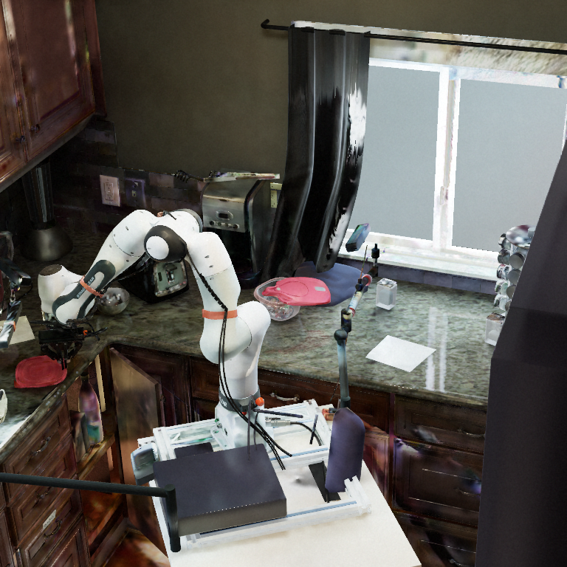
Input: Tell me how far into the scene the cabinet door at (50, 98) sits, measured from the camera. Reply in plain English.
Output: It's about 3.77 m away.
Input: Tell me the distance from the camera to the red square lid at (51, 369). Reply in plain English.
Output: Depth: 3.53 m.
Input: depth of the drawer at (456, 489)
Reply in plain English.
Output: I'd estimate 3.56 m.
